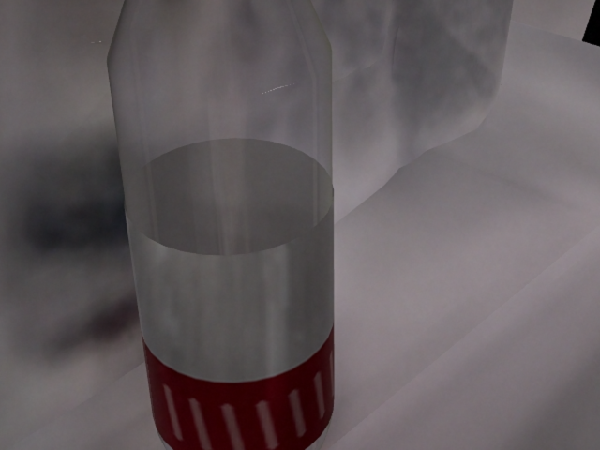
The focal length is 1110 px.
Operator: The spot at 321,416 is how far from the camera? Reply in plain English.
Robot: Around 377mm.
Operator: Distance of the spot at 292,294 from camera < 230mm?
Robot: No.
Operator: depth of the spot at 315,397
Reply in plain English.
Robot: I'd estimate 369mm.
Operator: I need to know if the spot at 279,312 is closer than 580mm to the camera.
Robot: Yes.
